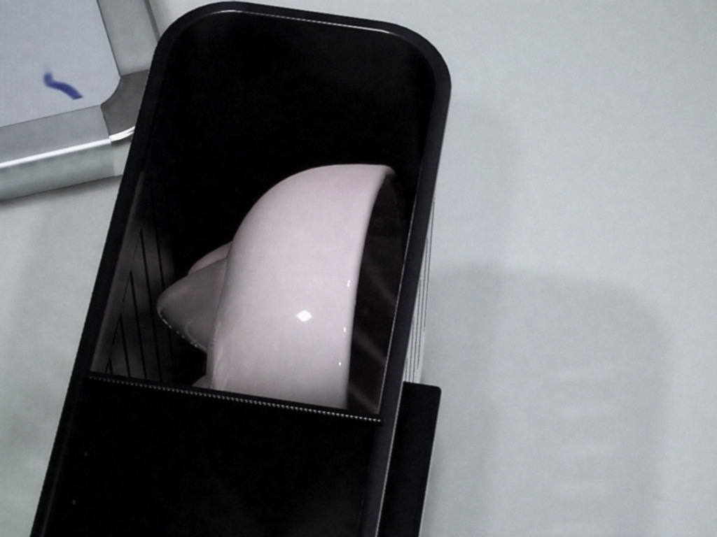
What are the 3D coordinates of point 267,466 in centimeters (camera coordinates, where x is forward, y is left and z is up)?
(48.3, 1.8, -3.9)

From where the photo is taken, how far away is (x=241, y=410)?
0.47 meters

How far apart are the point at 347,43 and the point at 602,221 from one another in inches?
5.15

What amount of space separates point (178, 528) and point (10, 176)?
0.14 meters

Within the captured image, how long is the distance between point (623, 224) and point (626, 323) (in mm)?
30

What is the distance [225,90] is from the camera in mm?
538

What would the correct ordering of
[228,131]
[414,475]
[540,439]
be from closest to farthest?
[414,475]
[228,131]
[540,439]

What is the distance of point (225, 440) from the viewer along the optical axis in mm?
477

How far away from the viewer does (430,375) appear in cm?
60.0

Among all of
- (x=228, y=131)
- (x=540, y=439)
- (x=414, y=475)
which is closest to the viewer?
(x=414, y=475)

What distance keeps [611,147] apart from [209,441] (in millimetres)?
199

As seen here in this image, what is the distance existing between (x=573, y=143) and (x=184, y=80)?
0.486ft

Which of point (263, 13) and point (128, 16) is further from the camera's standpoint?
point (128, 16)

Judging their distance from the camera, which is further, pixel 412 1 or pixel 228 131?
pixel 412 1

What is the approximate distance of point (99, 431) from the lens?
1.583 feet

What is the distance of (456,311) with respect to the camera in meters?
0.61

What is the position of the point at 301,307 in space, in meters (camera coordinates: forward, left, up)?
(0.499, 0.012, -0.008)

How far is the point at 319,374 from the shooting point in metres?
0.50

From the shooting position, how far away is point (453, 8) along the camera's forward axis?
66.3 cm

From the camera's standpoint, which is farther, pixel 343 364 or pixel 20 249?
pixel 20 249

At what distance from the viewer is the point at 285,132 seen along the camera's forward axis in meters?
0.55

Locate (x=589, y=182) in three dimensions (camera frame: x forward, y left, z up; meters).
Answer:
(0.633, -0.060, 0.022)

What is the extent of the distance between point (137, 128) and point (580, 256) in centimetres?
16.1
